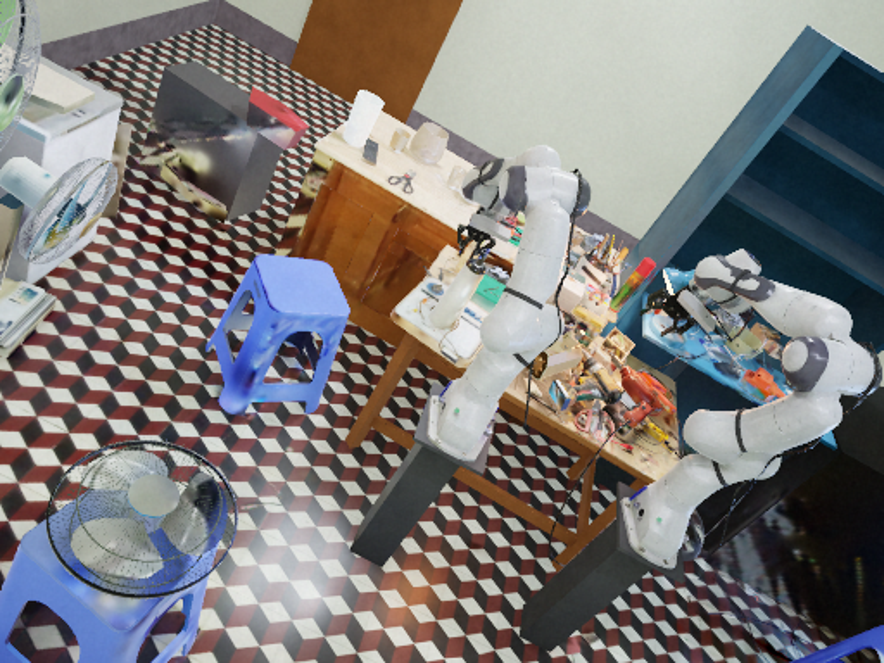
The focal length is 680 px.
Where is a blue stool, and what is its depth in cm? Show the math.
Pixel: (308, 290)
Endpoints: (253, 402), (301, 259)
Span in the image = √((301 − 253)² + (402 − 259)²) = 151 px
True span ≈ 49.9 cm
Distance = focal length × true span / span in the image = 680 × 49.9 / 151 = 224.7 cm
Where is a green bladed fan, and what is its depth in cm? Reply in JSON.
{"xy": [11, 97], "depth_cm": 134.2}
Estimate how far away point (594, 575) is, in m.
1.909
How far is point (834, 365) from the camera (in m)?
1.406
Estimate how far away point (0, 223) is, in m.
1.887
